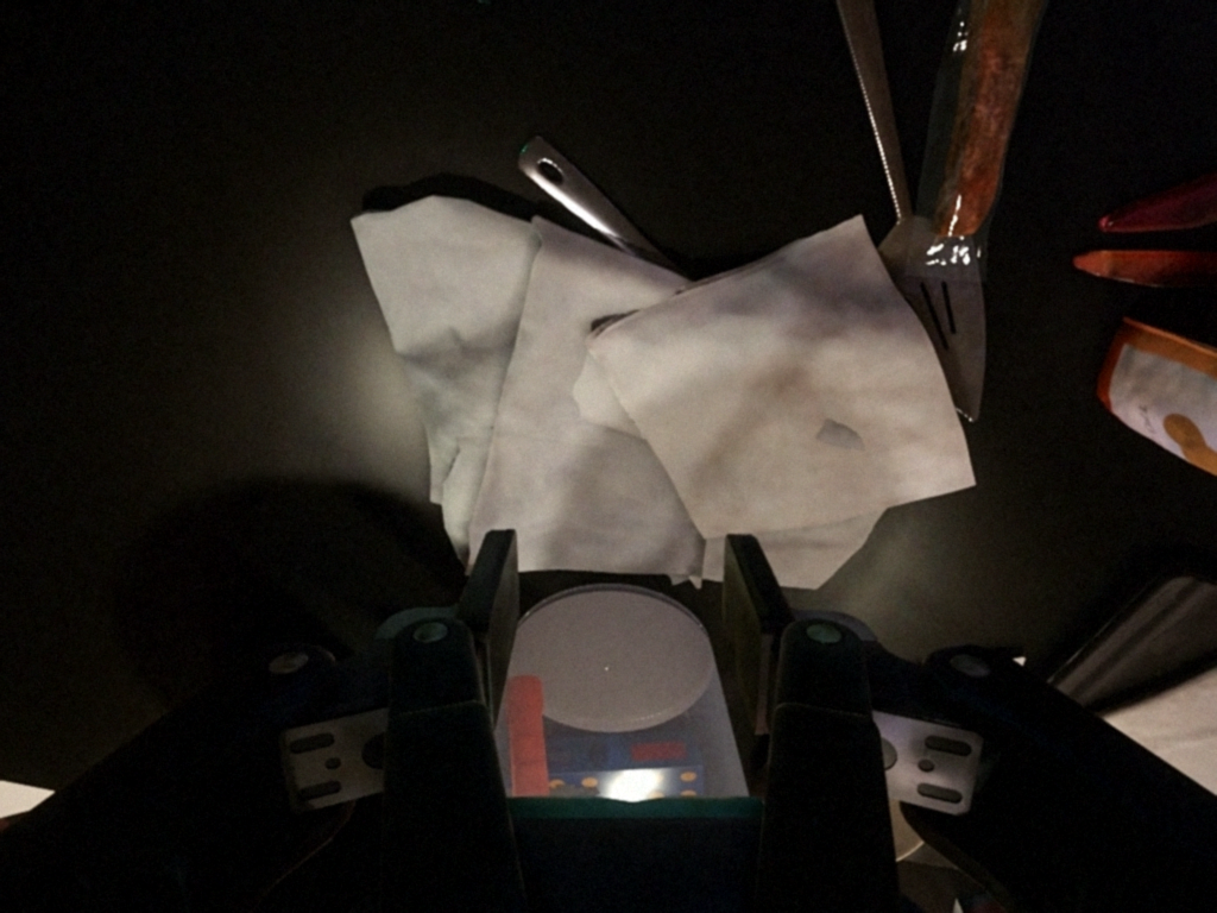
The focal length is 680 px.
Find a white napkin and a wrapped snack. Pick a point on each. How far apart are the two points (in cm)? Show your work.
White napkin: pixel (813, 351), depth ≈ 35.5 cm
Wrapped snack: pixel (966, 145), depth ≈ 32.6 cm
Difference in the image plane ≈ 11.5 cm
Depth difference = 35.5 - 32.6 = 2.9 cm
Straight-line distance = sqrt(difference in the image plane^2 + depth difference^2) = sqrt(11.5^2 + 2.9^2) = 11.9 cm
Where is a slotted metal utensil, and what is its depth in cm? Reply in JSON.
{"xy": [968, 342], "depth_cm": 37.6}
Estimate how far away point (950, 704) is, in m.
0.09
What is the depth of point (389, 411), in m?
0.41
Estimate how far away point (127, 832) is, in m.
0.07
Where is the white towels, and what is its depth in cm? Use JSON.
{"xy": [521, 287], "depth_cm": 36.2}
